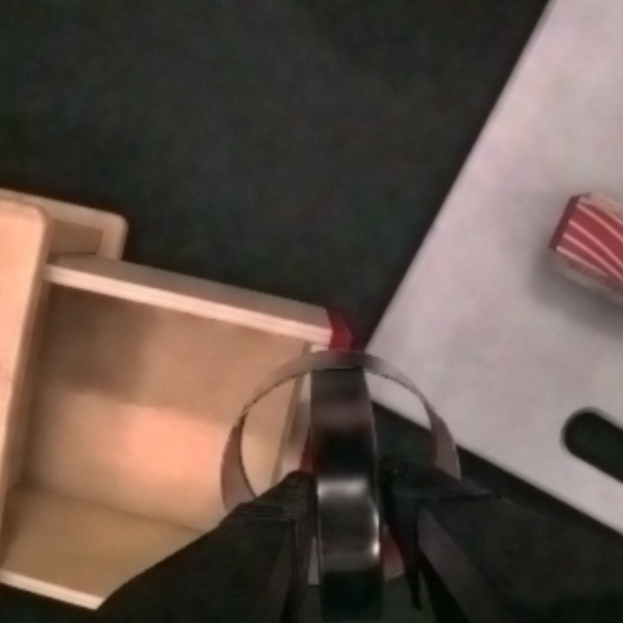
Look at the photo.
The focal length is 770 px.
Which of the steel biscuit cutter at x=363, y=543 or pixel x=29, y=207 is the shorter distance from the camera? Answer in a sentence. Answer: It looks like the steel biscuit cutter at x=363, y=543 is nearer.
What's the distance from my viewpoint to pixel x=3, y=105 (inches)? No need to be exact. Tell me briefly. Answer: Looks like 13 in.
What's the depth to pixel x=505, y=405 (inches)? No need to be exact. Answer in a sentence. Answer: That's 13 in.
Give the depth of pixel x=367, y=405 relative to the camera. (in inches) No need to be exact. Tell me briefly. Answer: Roughly 6 in from the viewpoint.
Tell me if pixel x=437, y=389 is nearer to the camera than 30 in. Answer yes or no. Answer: Yes
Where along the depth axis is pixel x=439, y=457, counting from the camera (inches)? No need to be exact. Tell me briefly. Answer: 8 in.
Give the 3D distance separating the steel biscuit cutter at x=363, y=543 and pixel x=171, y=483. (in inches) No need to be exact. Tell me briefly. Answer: approx 8 in
